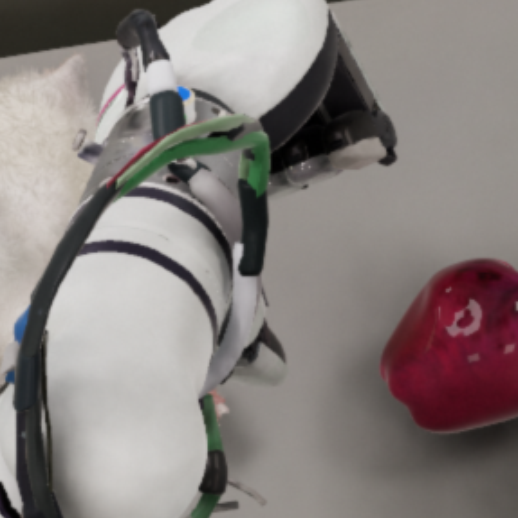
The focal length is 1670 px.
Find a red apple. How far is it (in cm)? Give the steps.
Position in the image: (464, 314)
Edge pixels: (457, 263), (497, 421)
Size in the image = sqrt((497 - 457)^2 + (421 - 263)^2) = 163 px
Actual size: about 7.3 cm
Distance from the camera = focal length * actual size / size in the image = 1670 * 7.3 / 163 = 74.8 cm
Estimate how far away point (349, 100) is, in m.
0.662
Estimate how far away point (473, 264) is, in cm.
75.8
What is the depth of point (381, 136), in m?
0.669
